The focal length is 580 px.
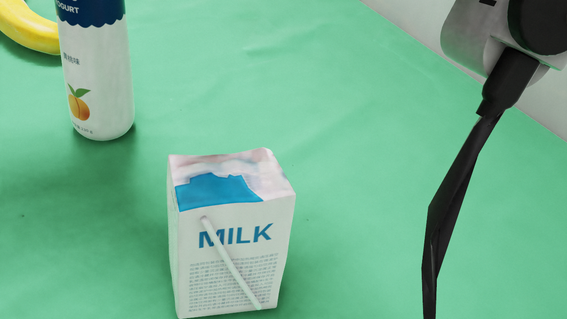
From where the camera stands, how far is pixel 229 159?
306mm

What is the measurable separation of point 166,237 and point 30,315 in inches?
3.77

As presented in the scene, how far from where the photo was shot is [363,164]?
47.5 cm

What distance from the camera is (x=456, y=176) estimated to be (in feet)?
0.448

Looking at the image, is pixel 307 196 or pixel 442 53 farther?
pixel 442 53

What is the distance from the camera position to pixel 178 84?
527 millimetres

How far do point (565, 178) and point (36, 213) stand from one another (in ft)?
1.390

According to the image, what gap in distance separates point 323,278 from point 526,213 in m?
0.184

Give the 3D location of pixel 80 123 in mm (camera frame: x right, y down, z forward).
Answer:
(-156, -28, 443)

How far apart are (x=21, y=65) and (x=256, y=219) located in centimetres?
33.7

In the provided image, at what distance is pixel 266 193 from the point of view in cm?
29.0

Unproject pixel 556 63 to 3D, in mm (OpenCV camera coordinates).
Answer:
(67, -24, 142)

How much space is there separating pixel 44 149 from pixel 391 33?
0.391 meters

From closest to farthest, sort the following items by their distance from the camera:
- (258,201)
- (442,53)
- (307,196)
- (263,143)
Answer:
(258,201)
(307,196)
(263,143)
(442,53)

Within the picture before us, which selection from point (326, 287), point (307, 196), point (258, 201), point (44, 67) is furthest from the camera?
point (44, 67)

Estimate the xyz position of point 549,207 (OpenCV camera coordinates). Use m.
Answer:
(0.214, 0.039, 0.464)

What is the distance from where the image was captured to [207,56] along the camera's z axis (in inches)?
22.32

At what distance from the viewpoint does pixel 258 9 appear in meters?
0.652

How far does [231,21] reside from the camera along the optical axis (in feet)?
2.046

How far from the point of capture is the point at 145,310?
35.1cm

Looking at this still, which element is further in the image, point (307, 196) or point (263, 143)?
point (263, 143)

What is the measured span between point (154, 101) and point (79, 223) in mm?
147

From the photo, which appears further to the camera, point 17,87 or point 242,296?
point 17,87
